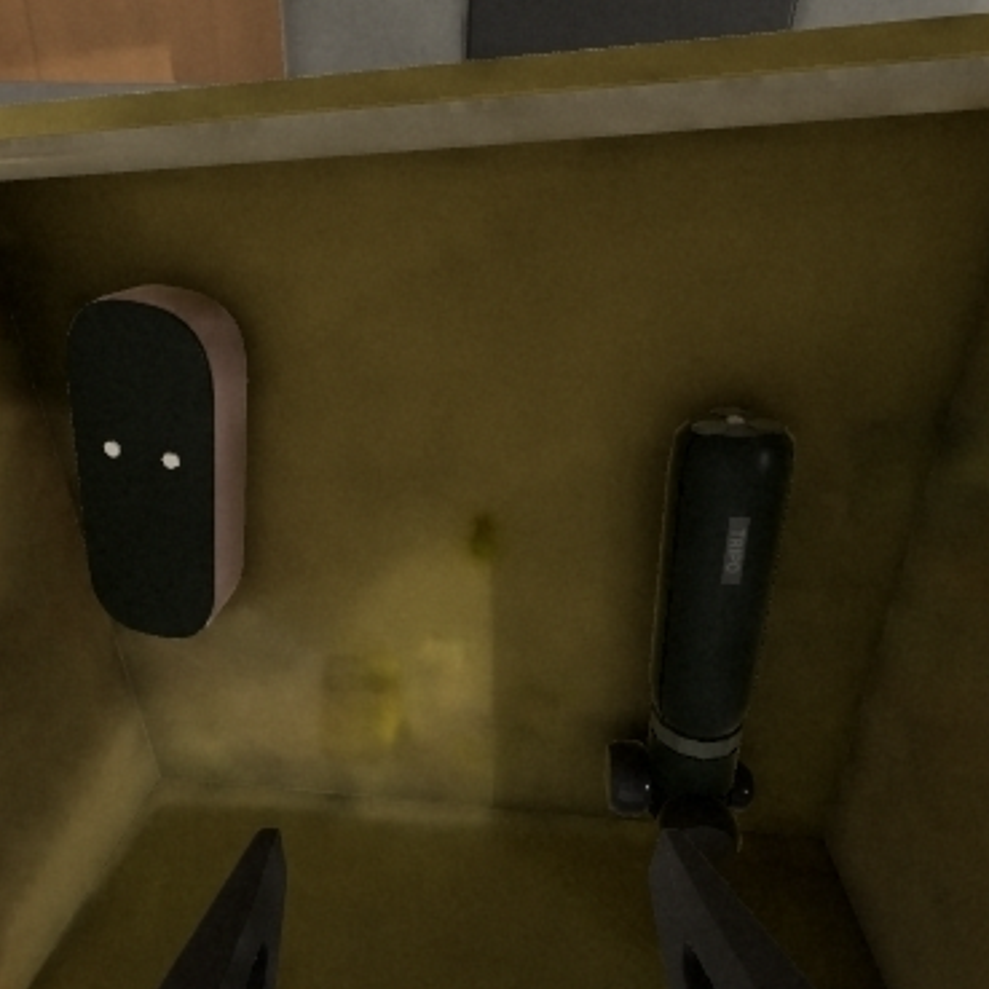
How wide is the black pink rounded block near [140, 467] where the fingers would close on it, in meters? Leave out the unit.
0.049
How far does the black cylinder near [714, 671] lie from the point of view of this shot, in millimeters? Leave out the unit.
193
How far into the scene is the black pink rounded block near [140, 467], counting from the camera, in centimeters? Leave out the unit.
19.8
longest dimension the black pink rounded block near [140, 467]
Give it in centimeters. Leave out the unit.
11.2
